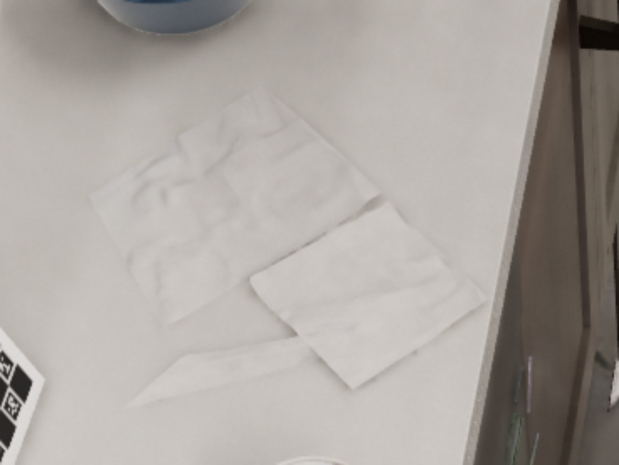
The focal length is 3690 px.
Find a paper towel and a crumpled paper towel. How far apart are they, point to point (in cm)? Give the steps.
Paper towel: at (230, 365), depth ≈ 259.2 cm
Crumpled paper towel: at (257, 202), depth ≈ 268.5 cm
Gap across the image ≈ 12.0 cm
Depth gap = 268.5 - 259.2 = 9.3 cm
Straight-line distance = √(gap across the image² + depth gap²) = √(12.0² + 9.3²) = 15.2 cm
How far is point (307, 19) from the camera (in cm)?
280.5
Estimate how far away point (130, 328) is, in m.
2.620
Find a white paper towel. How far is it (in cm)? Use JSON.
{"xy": [338, 284], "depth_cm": 263.4}
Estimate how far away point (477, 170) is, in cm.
270.0
